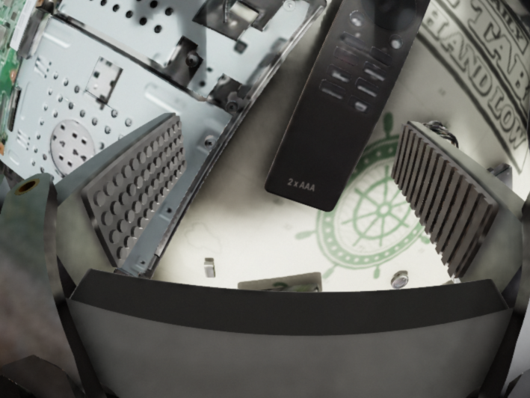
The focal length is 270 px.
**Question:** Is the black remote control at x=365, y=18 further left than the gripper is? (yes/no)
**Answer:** no

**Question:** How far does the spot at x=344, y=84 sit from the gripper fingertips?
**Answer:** about 44 mm

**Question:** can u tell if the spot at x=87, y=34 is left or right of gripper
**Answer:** left

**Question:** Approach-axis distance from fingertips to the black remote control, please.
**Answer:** about 36 mm

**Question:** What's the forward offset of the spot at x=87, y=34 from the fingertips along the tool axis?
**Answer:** about 28 mm

